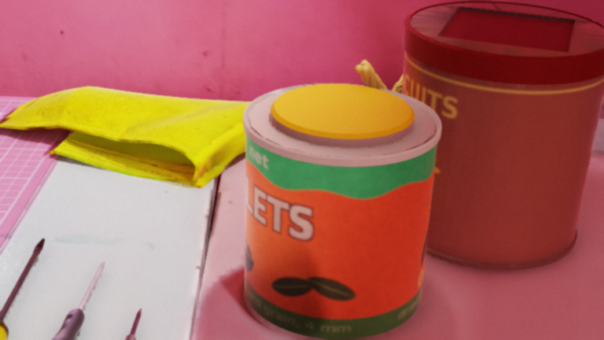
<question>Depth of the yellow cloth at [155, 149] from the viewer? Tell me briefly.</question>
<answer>About 66.7 centimeters.</answer>
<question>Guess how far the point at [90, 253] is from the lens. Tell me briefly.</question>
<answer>Roughly 53.0 centimeters from the viewpoint.</answer>
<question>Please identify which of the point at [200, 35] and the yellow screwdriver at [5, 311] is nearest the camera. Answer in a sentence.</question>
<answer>The closer one is the yellow screwdriver at [5, 311].</answer>
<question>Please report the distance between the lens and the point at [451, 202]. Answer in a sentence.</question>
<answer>It's about 52.3 centimeters away.</answer>
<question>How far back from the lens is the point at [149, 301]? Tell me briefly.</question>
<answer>Roughly 48.6 centimeters.</answer>
